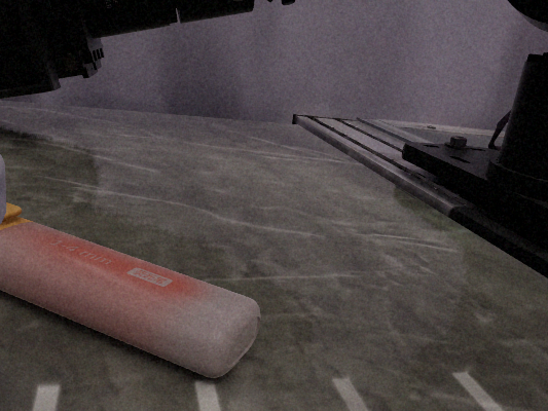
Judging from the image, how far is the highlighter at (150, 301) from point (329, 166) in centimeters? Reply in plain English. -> Roughly 22.7 centimeters.
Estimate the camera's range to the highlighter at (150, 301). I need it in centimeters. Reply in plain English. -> Around 11.5 centimeters.
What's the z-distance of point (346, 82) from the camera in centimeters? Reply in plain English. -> 54.0 centimeters, roughly.
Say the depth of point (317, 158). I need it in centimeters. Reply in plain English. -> It's roughly 34.7 centimeters from the lens.
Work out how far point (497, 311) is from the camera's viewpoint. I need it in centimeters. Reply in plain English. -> It's 16.6 centimeters away.
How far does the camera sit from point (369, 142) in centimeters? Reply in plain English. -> Depth: 42.3 centimeters.
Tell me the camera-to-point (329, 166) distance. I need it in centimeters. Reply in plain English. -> Point (329, 166) sits about 32.9 centimeters away.
